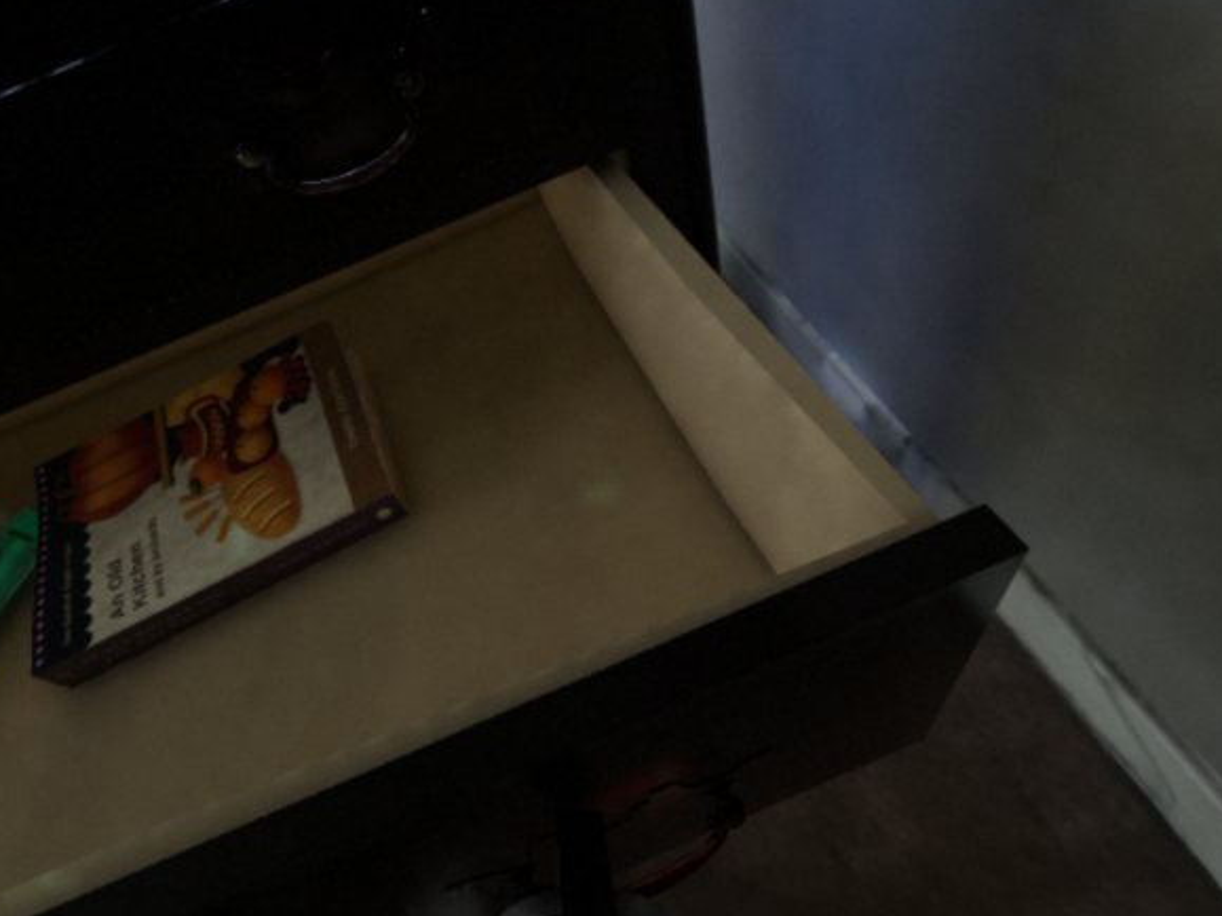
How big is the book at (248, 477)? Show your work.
Real span ≈ 20.4 cm
Endpoints: (34, 588), (377, 412)
Span in the image = √((377 − 34)² + (588 − 412)²) = 386 px
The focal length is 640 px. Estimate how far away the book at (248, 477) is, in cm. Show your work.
Depth = focal length × real span ÷ span in the image = 640 × 20.4 ÷ 386 = 33.8 cm
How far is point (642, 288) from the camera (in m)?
0.287
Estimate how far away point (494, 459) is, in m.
0.364
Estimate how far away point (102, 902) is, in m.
0.135
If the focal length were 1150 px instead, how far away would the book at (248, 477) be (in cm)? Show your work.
Depth = focal length × real span ÷ span in the image = 1150 × 20.4 ÷ 386 = 60.8 cm
